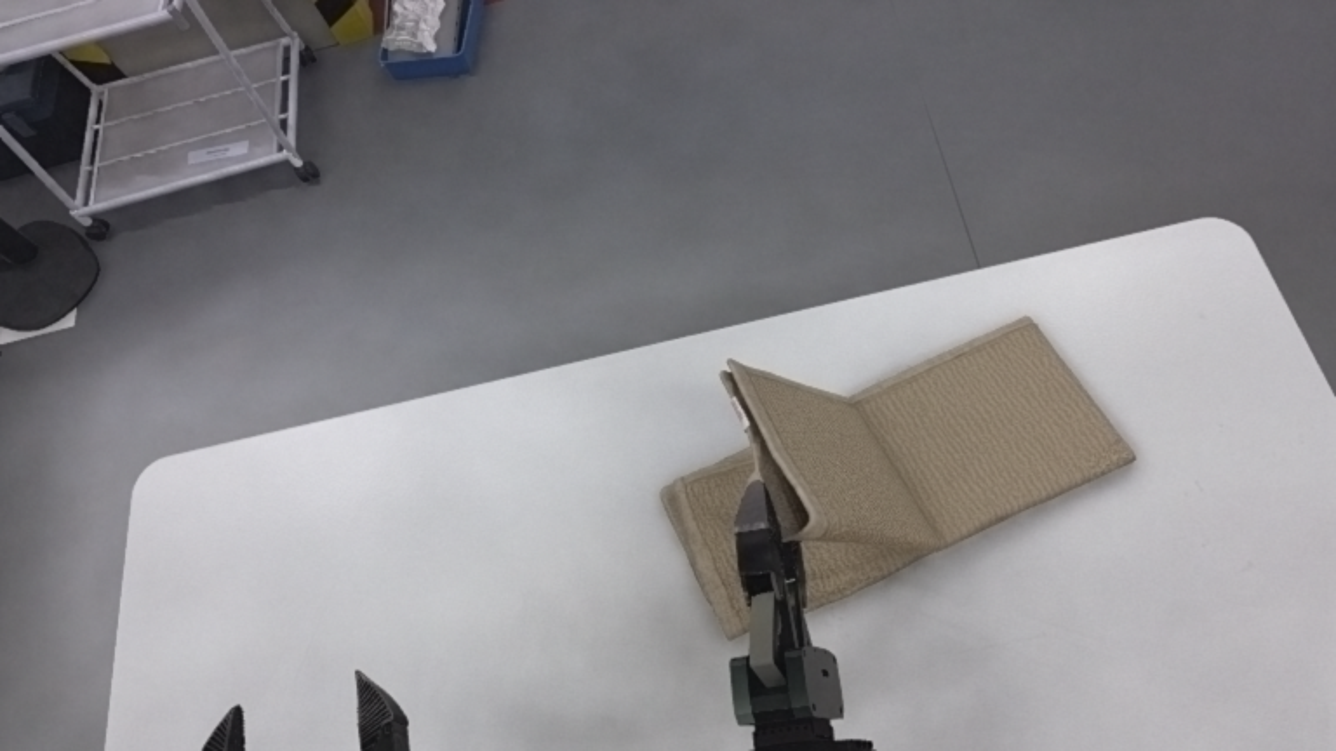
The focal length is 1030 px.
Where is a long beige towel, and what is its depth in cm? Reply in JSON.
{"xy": [952, 440], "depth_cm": 93.2}
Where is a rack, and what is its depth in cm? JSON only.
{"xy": [235, 152], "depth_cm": 236.2}
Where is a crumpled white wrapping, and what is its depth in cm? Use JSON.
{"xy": [414, 26], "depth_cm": 243.0}
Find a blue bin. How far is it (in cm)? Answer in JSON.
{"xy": [411, 68], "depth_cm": 243.8}
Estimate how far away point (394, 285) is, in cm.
219.7
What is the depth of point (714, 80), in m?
2.287
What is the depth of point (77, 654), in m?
1.938
